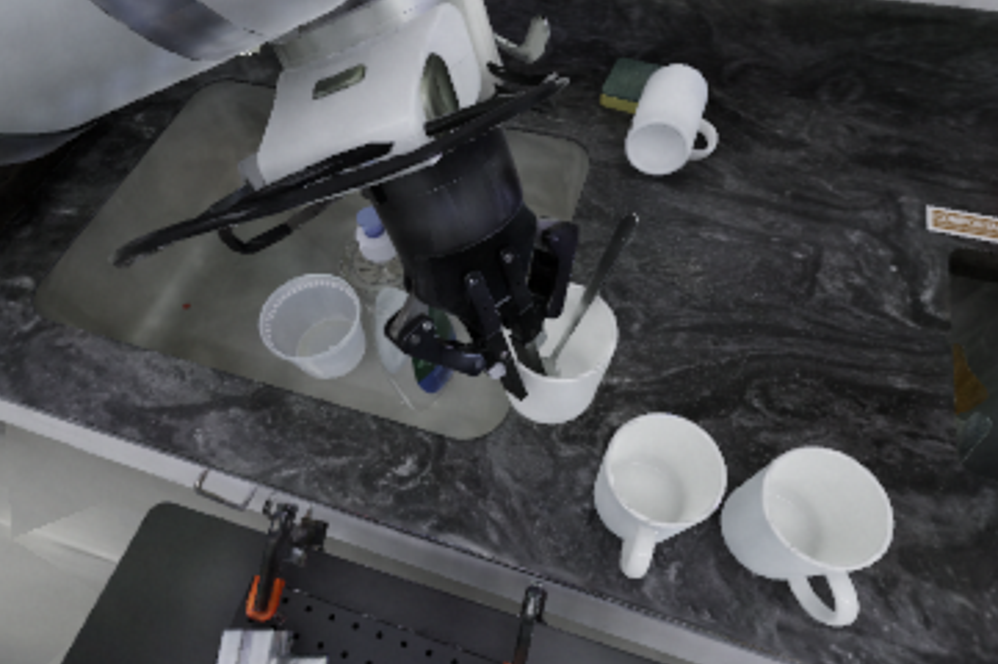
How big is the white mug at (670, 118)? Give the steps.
Actual size ≈ 10.5 cm
Edge pixels: (670, 67), (670, 173)
Apparent size = 173 - 67 = 106 px
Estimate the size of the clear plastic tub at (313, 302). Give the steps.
Actual size ≈ 12.5 cm
Edge pixels: (312, 273), (312, 376)
Apparent size = 376 - 273 = 103 px
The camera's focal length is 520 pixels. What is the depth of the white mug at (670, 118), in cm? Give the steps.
Depth = focal length * actual size / apparent size = 520 * 10.5 / 106 = 51.5 cm
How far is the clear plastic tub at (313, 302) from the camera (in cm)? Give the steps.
Depth = focal length * actual size / apparent size = 520 * 12.5 / 103 = 63.1 cm
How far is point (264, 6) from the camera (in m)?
0.121
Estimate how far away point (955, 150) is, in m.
0.557
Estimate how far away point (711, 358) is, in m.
0.469
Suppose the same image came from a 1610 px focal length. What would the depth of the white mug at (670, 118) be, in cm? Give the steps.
Depth = focal length * actual size / apparent size = 1610 * 10.5 / 106 = 159.5 cm
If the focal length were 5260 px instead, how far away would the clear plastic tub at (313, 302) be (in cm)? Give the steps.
Depth = focal length * actual size / apparent size = 5260 * 12.5 / 103 = 638.3 cm
